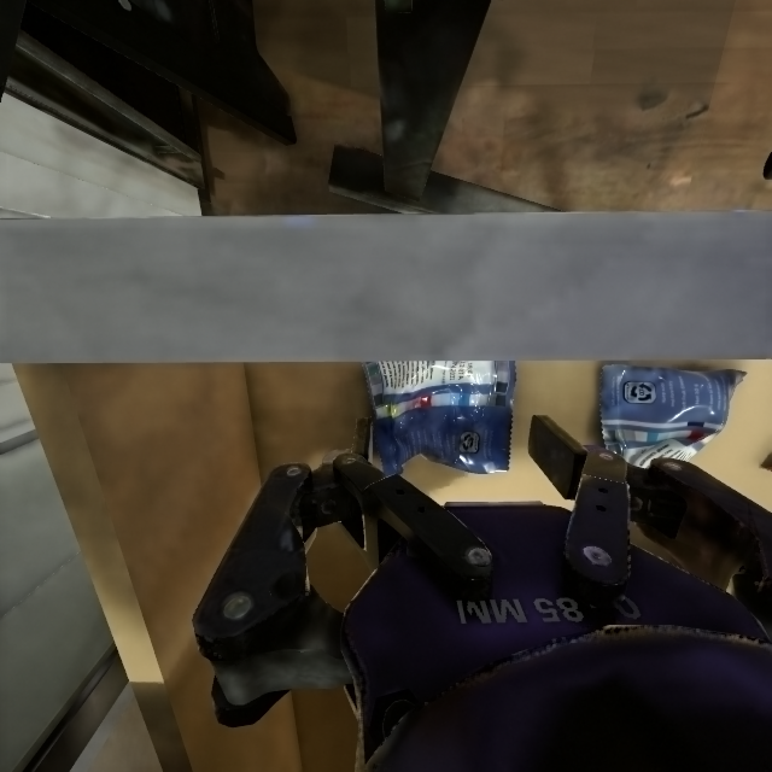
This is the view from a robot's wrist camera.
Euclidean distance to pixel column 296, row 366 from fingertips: 9 centimeters
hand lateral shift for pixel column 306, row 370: 8 centimeters left
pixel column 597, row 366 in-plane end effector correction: 8 centimeters right, then 3 centimeters up
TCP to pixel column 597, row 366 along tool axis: 1 centimeter
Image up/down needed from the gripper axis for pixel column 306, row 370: up
